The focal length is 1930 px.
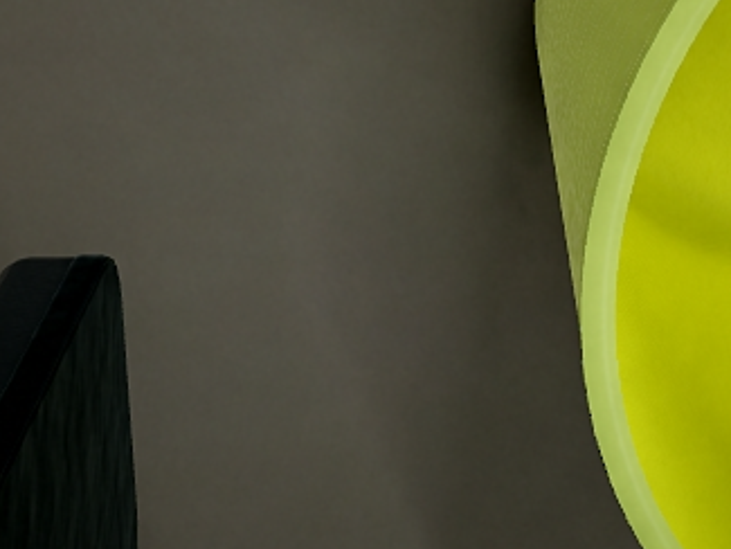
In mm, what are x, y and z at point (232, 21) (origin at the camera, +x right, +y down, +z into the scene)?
(-14, -26, 198)

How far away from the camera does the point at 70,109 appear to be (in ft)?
0.657

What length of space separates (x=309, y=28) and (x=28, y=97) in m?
0.030

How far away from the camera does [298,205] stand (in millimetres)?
206

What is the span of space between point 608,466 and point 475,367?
0.084 meters

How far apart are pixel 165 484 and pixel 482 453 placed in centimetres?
3.6

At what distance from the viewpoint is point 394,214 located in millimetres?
208

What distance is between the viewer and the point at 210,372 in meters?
0.213

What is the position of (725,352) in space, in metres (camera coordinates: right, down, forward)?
(0.034, 0.007, 0.183)

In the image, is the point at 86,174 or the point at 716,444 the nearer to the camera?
the point at 716,444

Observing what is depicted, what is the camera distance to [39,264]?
0.356 feet

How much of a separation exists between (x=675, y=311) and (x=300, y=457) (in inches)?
2.08

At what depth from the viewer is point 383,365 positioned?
0.703 feet

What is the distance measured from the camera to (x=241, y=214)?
20.6 centimetres

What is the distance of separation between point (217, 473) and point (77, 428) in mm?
117

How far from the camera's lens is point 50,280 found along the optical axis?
10.6cm

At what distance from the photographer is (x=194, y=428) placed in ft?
0.705

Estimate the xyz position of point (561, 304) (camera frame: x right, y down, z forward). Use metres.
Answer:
(0.022, 0.003, 0.214)

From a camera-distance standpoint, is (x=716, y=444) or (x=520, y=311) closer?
(x=716, y=444)
